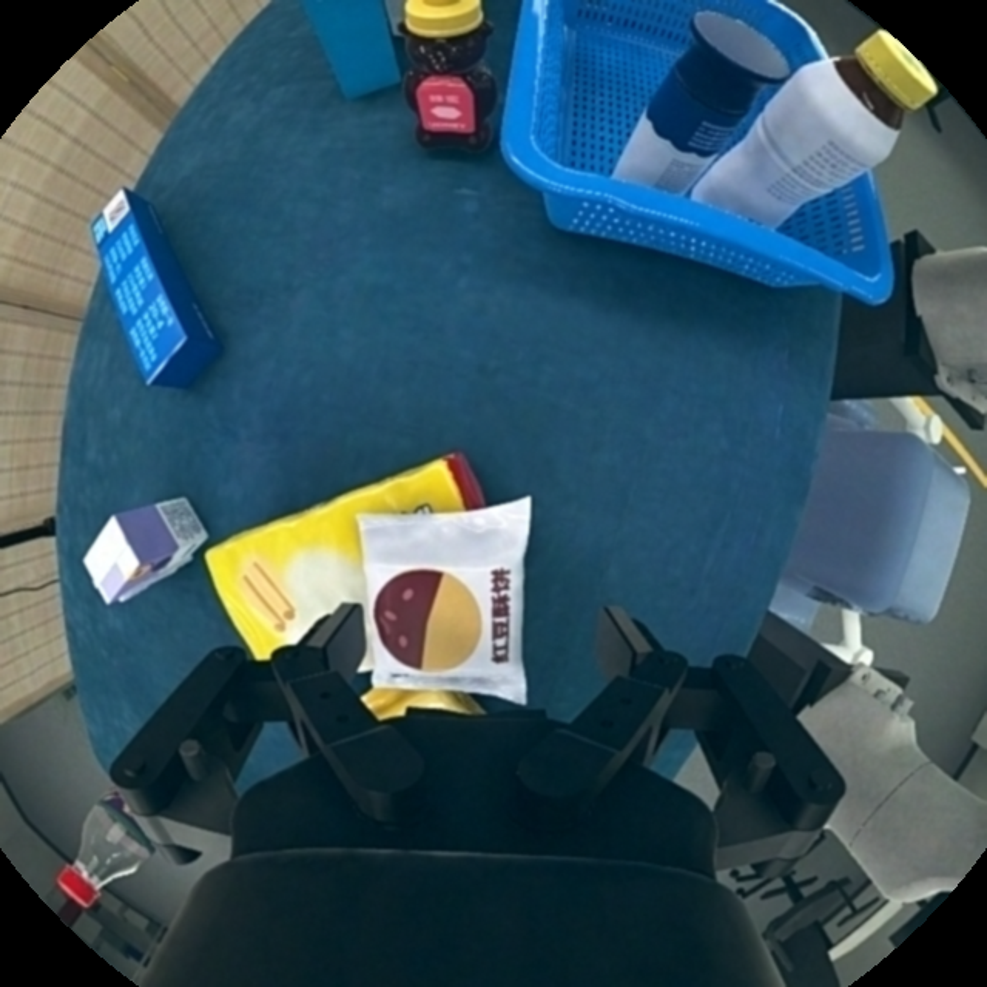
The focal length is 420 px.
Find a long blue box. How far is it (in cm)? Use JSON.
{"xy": [168, 340], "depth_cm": 21.6}
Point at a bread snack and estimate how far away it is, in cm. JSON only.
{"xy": [429, 642], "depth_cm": 18.4}
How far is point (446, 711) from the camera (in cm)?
8.3
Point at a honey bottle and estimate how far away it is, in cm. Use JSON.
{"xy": [443, 71], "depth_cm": 15.1}
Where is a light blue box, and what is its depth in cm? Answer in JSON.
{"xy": [366, 42], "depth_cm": 17.4}
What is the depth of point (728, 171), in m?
0.187
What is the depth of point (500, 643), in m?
0.186
